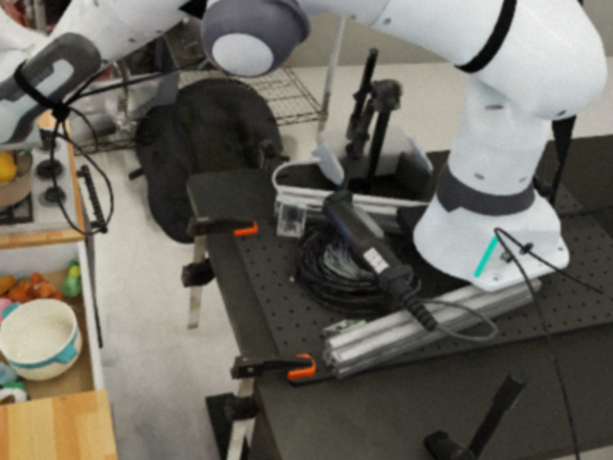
Estimate depth: the orange plush toy seen at [37, 285]. Round it. Tell me briefly.

Roughly 118 cm.

What's the distance between the enabling switch seen at [373, 251] and the orange plush toy seen at [37, 285]? Round it. Tell me briefly.

It comes to 56 cm.

Between pixel [82, 303] and pixel [497, 347], how far is it? Round it. Tell me briefly.

68 cm

Guess how far the enabling switch seen at [373, 251] is from the lens. Round it. Tell me briefly.

Somewhere near 102 cm.

